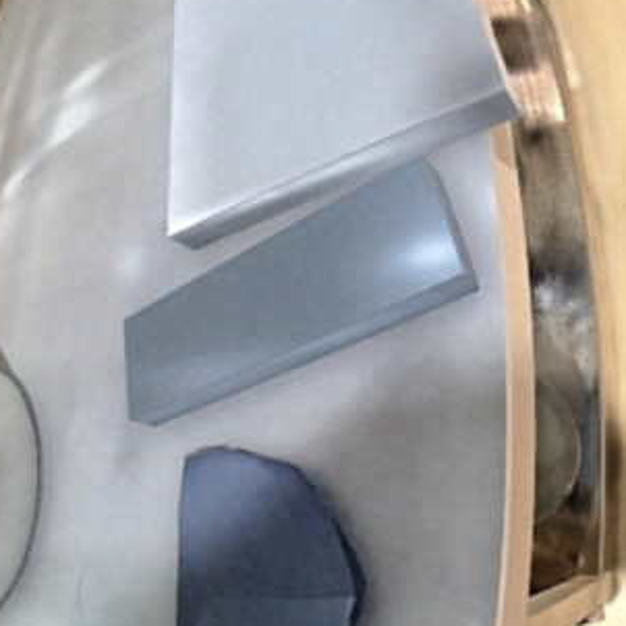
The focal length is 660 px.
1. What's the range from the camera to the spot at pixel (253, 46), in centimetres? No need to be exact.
approx. 30 cm
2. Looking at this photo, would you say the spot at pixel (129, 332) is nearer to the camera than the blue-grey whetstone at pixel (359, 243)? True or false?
false
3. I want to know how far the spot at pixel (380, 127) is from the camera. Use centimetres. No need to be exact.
approx. 24 cm
